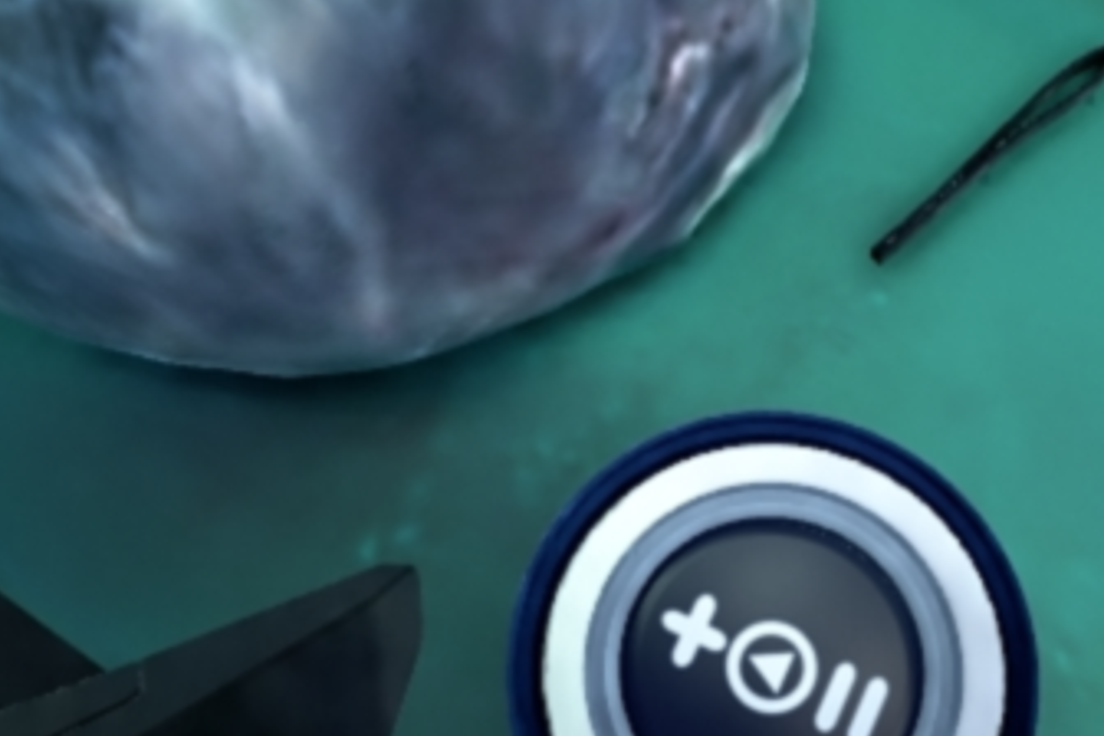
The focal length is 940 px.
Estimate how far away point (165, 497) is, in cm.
25.4
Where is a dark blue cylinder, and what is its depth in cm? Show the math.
Pixel: (780, 573)
Endpoints: (506, 681), (1038, 681)
Size in pixels = 1038 - 506 = 532 px
Real size ≈ 8.5 cm
Distance from the camera = focal length · real size / size in pixels = 940 · 8.5 / 532 = 15.0 cm
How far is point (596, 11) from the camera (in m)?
0.192
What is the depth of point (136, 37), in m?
0.152
